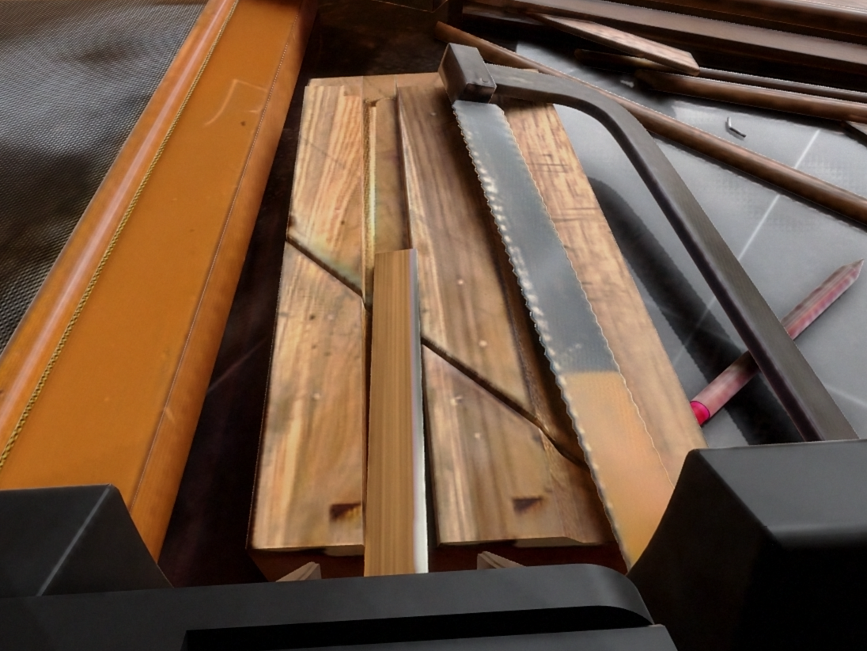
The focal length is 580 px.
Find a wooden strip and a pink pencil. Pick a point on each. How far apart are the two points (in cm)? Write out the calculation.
Wooden strip: at (397, 345), depth ≈ 21.2 cm
Pink pencil: at (804, 310), depth ≈ 25.9 cm
Gap in the image plane ≈ 18.5 cm
Depth gap = 25.9 − 21.2 = 4.7 cm
Total distance = √(gap in the image plane² + depth gap²) = √(18.5² + 4.7²) = 19.1 cm
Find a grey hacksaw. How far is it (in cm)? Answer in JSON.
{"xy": [547, 262], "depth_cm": 23.5}
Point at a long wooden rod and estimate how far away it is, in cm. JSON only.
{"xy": [845, 205], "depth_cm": 30.9}
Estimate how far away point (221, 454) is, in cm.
23.4
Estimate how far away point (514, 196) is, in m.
0.258
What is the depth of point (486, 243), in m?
0.249
